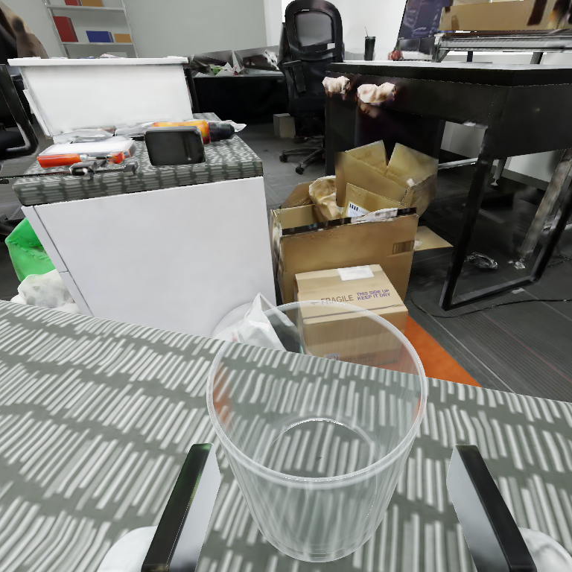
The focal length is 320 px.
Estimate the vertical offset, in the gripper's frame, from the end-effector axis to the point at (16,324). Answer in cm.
3.7 centimetres down
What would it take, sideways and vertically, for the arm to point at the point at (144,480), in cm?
9.9 centimetres left / 6.2 centimetres down
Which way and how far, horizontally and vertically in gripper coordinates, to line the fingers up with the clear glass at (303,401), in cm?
1.5 centimetres left / 3.8 centimetres down
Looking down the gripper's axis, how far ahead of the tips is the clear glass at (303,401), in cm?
5.4 centimetres
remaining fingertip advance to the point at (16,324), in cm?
14.0 centimetres
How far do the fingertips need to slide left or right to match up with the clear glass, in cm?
1.5 centimetres left
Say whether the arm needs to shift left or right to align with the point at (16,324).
left
